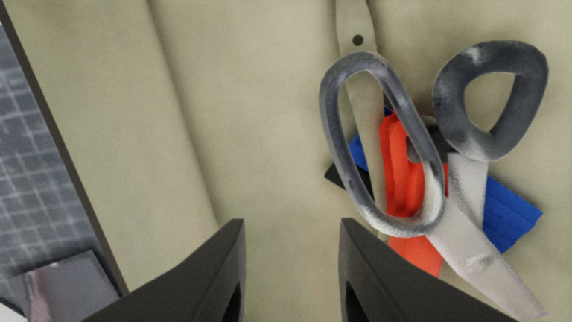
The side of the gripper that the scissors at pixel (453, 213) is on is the right.
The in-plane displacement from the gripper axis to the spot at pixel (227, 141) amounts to 2.8 centimeters left and 2.8 centimeters down.
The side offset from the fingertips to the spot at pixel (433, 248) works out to 6.3 centimeters right.
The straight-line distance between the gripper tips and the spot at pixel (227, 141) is 11.7 centimeters.
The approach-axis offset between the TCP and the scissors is 8.0 centimeters.
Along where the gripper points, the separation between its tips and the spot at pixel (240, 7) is 11.2 centimeters.
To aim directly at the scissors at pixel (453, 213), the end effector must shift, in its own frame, down.
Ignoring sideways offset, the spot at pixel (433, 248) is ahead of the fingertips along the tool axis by 8.2 centimeters.
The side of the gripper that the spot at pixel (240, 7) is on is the left.
